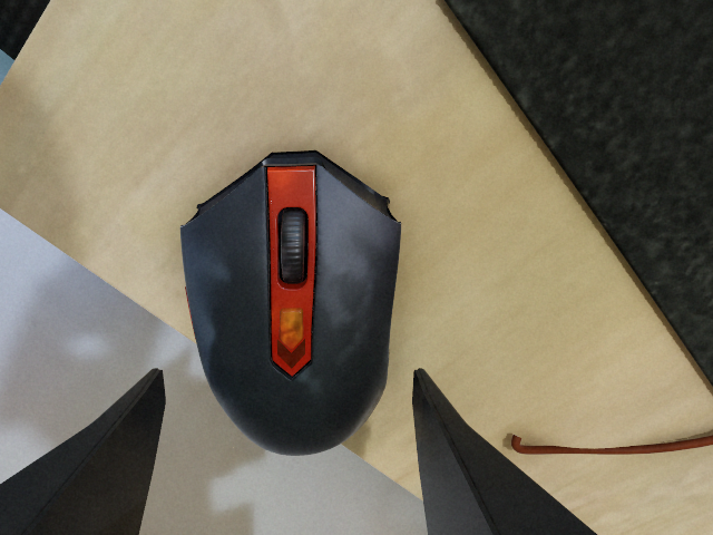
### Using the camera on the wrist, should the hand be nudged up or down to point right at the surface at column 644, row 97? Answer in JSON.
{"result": "up"}

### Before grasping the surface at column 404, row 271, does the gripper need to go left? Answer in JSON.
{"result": false}

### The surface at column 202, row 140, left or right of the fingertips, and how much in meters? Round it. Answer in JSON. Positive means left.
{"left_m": 0.03}

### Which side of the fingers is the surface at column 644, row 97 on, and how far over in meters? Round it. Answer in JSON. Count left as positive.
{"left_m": -0.10}

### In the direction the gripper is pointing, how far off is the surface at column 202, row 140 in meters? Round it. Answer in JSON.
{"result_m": 0.02}

